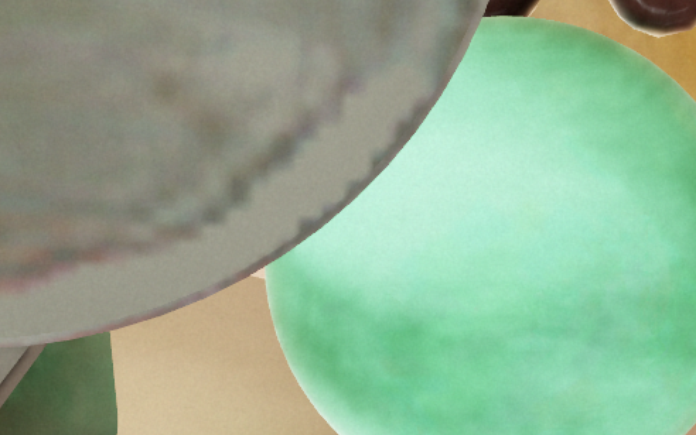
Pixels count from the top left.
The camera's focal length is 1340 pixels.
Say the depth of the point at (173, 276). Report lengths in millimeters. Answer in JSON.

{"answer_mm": 83}

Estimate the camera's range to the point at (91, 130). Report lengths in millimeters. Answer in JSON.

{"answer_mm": 80}

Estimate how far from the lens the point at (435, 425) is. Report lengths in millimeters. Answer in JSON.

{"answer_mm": 156}

